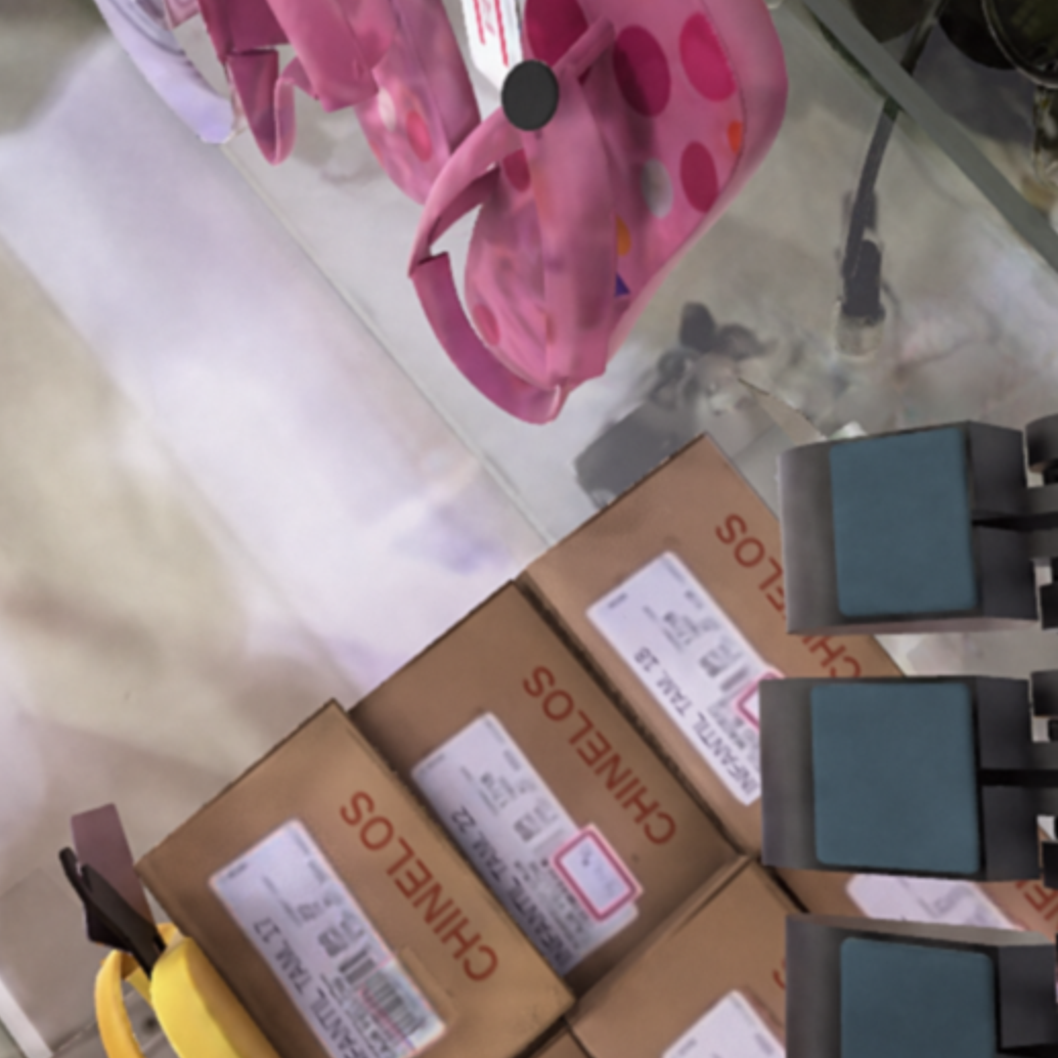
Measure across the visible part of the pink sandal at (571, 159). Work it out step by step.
Real span ≈ 5.1 cm
Edges: (483, 121), (715, 222)
Span in pixels = √((715 - 483)² + (222 - 121)²) = 253 px
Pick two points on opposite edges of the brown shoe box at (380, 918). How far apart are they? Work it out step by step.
Real span ≈ 6.4 cm
Edges: (253, 1021), (461, 853)
Span in pixels = √((461 - 253)² + (1021 - 853)²) = 267 px
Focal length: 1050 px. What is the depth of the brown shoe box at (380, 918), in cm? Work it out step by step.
Depth = focal length · real span / span in pixels = 1050 · 6.4 / 267 = 25.2 cm
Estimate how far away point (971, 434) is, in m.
0.128
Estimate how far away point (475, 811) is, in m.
0.268
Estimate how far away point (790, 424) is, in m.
0.240
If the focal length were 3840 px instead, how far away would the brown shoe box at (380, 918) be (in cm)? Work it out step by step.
Depth = focal length · real span / span in pixels = 3840 · 6.4 / 267 = 92.0 cm
